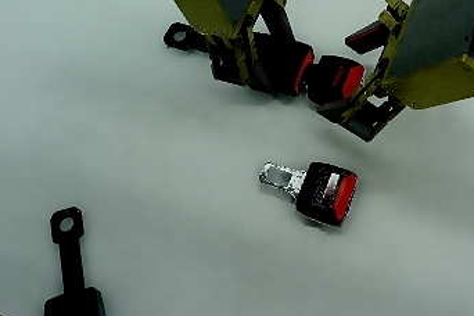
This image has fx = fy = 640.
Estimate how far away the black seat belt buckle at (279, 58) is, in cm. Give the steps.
True size ~ 5.0 cm
Edges: (271, 83), (286, 37)
Apparent size = sqrt((286 - 271)**2 + (83 - 37)**2) = 48 px
Distance = focal length * true size / apparent size = 640 * 5.0 / 48 = 66.7 cm
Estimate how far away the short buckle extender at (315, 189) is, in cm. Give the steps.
True size ~ 9.1 cm
Edges: (260, 171), (352, 202)
Apparent size = sqrt((352 - 260)**2 + (202 - 171)**2) = 97 px
Distance = focal length * true size / apparent size = 640 * 9.1 / 97 = 60.0 cm
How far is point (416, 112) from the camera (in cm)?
63.8
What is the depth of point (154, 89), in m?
0.658
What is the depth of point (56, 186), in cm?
62.0
